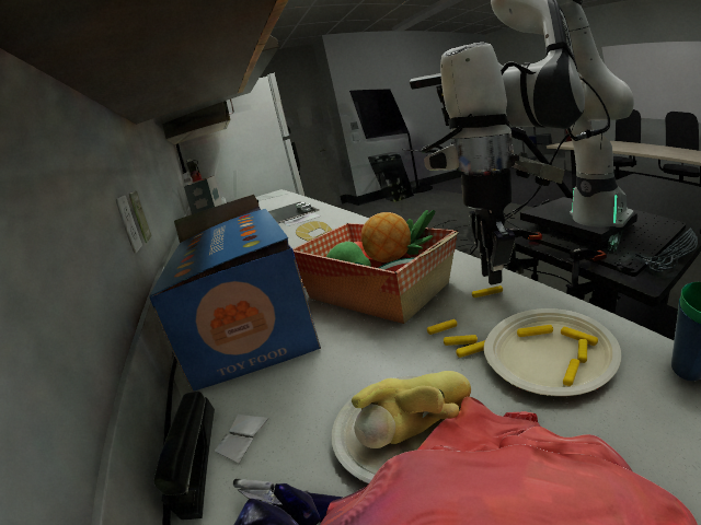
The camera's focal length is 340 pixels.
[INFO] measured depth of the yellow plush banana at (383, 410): 300 mm
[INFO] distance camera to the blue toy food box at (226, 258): 418 mm
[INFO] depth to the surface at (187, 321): 413 mm
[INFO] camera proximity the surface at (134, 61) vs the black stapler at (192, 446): The black stapler at (192, 446)
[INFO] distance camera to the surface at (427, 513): 143 mm
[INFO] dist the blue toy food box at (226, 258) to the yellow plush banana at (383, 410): 266 mm
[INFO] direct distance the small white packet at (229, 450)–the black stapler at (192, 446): 48 mm
